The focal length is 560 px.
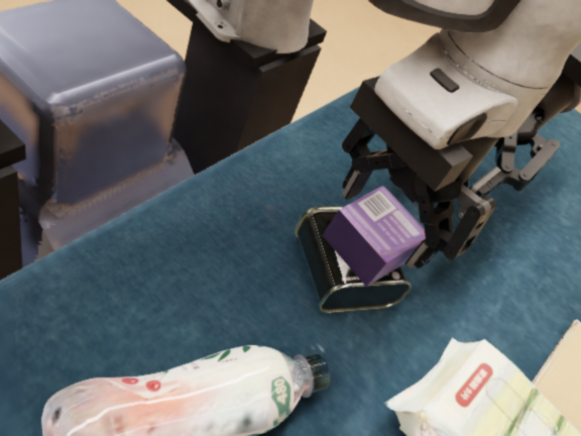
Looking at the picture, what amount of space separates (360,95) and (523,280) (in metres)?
0.396

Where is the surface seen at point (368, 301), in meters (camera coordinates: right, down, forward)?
(0.079, 0.084, 0.563)

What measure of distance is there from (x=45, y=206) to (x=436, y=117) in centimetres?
53.1

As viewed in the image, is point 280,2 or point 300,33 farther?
point 300,33

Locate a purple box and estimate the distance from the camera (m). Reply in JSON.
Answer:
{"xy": [378, 230], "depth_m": 0.516}

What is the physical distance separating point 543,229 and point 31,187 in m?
0.666

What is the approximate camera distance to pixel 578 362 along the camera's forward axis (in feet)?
1.965

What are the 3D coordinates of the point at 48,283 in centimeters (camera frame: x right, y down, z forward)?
(-20.5, 5.5, 48.6)

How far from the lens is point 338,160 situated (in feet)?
2.331

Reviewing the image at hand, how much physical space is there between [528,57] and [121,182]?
1.881 ft

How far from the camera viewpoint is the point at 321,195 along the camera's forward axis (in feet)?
2.167

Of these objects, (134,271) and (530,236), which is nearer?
(134,271)

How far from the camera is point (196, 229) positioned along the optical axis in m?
0.571

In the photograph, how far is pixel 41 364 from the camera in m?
0.442

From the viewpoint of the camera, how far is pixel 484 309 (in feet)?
2.053

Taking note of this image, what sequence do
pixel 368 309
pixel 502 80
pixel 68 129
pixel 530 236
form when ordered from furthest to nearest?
1. pixel 530 236
2. pixel 68 129
3. pixel 368 309
4. pixel 502 80

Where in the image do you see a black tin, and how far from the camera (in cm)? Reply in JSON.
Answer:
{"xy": [325, 266], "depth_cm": 53.8}

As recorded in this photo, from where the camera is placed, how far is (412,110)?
14.23 inches

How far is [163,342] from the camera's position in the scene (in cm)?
48.4
